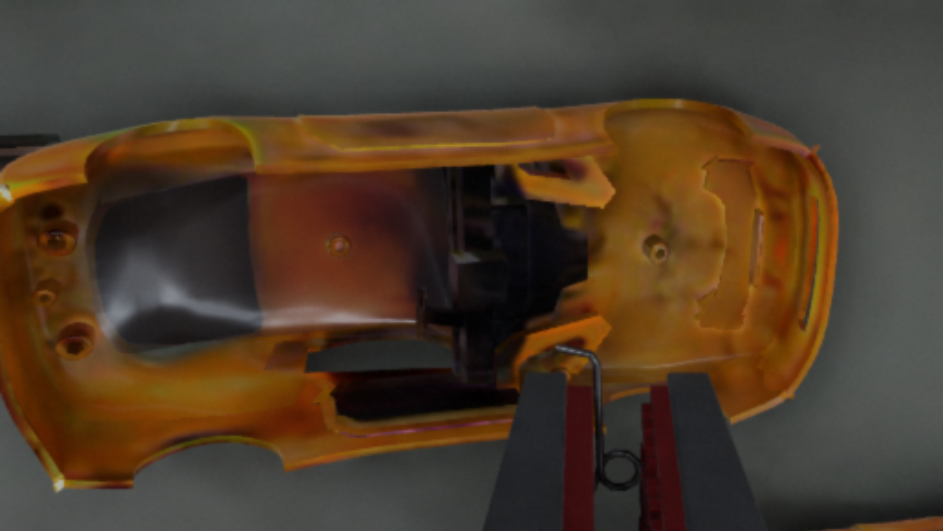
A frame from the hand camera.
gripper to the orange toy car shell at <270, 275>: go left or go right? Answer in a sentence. With the gripper as reference, the orange toy car shell at <270, 275> sits to the left.
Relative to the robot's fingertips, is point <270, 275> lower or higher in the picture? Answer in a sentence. Point <270, 275> is higher in the picture.
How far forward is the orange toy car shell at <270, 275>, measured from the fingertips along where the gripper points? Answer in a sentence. Projected onto the approach axis, the distance from the fingertips to the orange toy car shell at <270, 275> comes to 7.3 cm.
